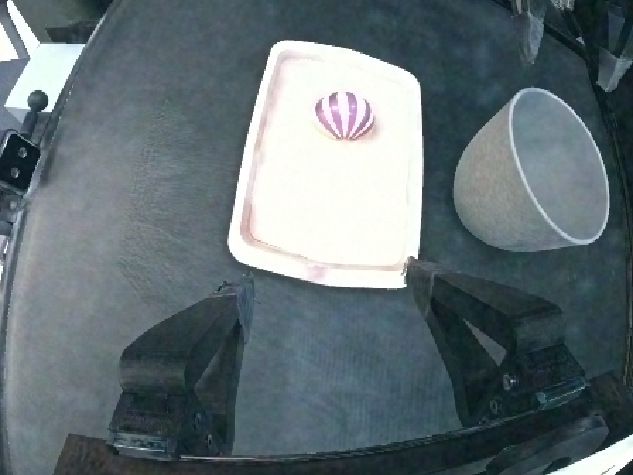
the grey rounded container seen at 560,194 distance to camera	26.1cm
the surface at 238,164 or the surface at 16,65 farther away	the surface at 16,65
real distance the grey rounded container seen at 560,194 to the pale pink tray seen at 355,204	19.8cm
